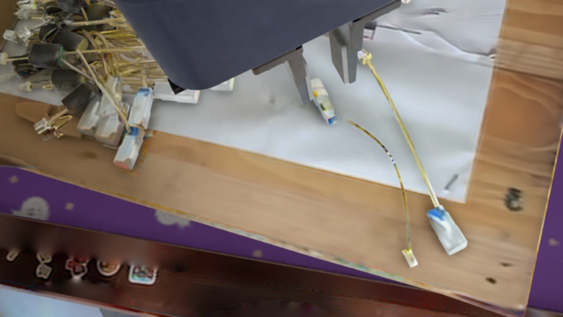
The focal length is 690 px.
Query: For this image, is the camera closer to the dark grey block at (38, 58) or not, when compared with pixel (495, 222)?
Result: No.
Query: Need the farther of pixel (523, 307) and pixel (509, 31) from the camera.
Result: pixel (509, 31)
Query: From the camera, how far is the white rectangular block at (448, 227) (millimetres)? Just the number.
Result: 395
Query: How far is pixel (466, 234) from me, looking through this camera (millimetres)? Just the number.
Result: 401
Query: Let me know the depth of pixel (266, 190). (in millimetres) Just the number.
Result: 430
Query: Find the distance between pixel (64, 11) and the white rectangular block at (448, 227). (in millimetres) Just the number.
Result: 297
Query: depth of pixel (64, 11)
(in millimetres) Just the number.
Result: 479
